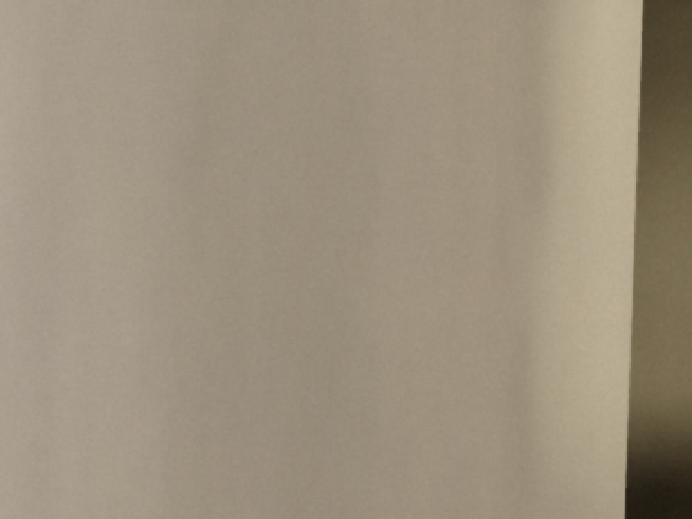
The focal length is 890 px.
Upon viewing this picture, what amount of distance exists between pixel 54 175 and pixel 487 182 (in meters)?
0.023

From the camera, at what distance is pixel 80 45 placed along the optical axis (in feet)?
0.149

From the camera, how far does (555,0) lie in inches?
1.88

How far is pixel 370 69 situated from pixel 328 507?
2.3 cm

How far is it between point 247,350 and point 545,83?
0.021 m

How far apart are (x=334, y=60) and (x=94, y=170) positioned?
0.014 m

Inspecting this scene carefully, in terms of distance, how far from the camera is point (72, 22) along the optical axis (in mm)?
45

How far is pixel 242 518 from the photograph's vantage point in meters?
0.046

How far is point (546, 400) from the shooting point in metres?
0.050

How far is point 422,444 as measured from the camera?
4.7 centimetres

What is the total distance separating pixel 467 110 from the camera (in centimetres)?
4.6

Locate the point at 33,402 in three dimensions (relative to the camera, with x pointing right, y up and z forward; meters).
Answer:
(-0.018, -0.008, 0.049)

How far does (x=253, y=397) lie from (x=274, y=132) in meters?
0.014

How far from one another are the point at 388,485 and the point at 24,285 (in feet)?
0.075

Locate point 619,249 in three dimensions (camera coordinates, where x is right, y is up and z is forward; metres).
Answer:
(0.017, 0.001, 0.055)

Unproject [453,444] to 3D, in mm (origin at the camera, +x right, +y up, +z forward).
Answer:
(6, -10, 47)

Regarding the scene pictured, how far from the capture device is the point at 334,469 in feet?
0.151

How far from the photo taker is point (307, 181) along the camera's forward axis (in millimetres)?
45
